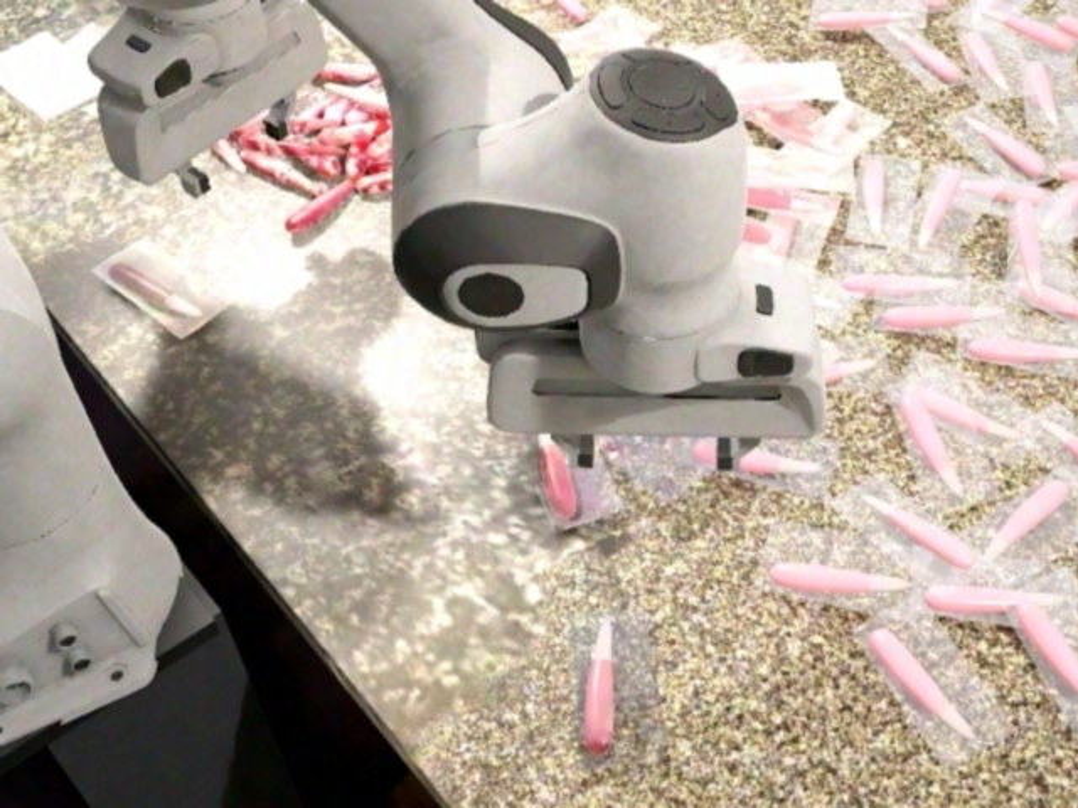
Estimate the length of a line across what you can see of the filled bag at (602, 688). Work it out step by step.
Actual size: about 5.6 cm
Opposite edges: (572, 692), (654, 683)
Size in the image = sqrt((654 - 572)^2 + (692 - 683)^2) = 82 px
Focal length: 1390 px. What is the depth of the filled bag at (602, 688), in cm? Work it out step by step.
Depth = focal length * actual size / size in the image = 1390 * 5.6 / 82 = 94.9 cm
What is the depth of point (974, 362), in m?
1.146
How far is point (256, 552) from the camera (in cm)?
101.5
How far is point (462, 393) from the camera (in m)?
1.115
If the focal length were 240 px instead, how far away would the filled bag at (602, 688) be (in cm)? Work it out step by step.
Depth = focal length * actual size / size in the image = 240 * 5.6 / 82 = 16.4 cm
